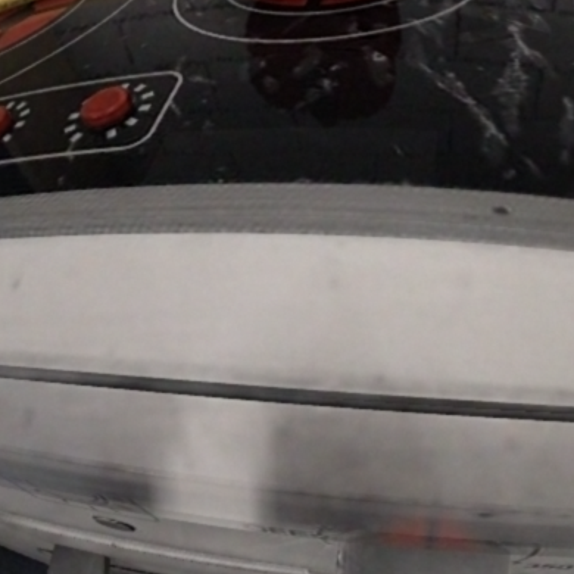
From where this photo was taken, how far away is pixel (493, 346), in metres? 0.08 metres, roughly.
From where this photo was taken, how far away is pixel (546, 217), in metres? 0.09 metres, roughly.
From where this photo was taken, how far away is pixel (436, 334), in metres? 0.08 metres, roughly.
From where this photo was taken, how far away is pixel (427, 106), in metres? 0.11 metres, roughly.
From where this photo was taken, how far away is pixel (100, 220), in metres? 0.11 metres, roughly.
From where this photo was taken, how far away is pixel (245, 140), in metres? 0.11 metres, roughly.
